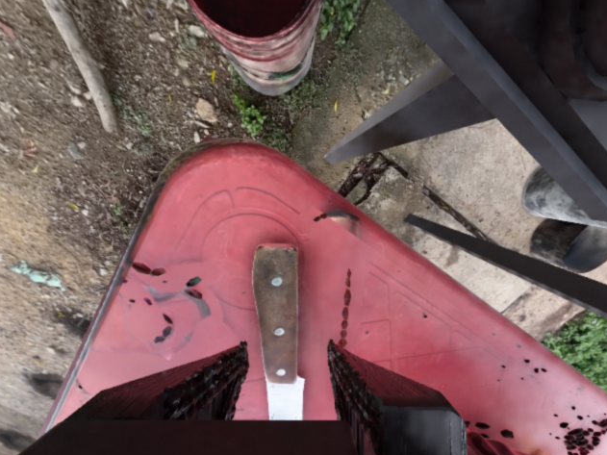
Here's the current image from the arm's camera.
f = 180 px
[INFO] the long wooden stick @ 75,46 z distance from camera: 565 mm
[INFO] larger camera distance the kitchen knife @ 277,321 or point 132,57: Point 132,57
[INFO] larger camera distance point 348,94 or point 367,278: Point 348,94
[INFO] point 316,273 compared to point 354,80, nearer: Point 316,273
